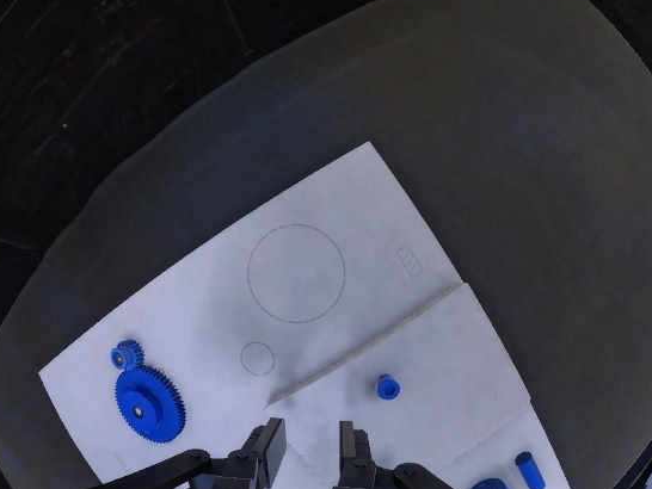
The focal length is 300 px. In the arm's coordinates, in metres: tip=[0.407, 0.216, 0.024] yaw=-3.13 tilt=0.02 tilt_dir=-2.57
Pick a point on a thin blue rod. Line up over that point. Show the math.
Thin blue rod: at (530, 472)
Spot straight below the gripper: (316, 412)
Error right in the picture ~ 0.162 m
Error up in the picture ~ -0.080 m
Picture right, in the arm's axes = (cos(yaw), sin(yaw)) = (cos(-3.13), sin(-3.13)) = (-1.000, -0.012)
Picture up, in the arm's axes = (-sin(yaw), cos(yaw)) = (0.012, -1.000)
Move = error right * picture right + error up * picture up = 0.162 * (-1.000, -0.012) + (-0.080) * (0.012, -1.000) = (-0.163, 0.078) m
Goal = tip + move = (0.407, 0.216) + (-0.163, 0.078) = (0.244, 0.294) m
Distance to move = sqrt((-0.163)**2 + 0.078**2) = 0.181 m
Already lined up (within 0.02 m)? 0.181 >= 0.02, so no
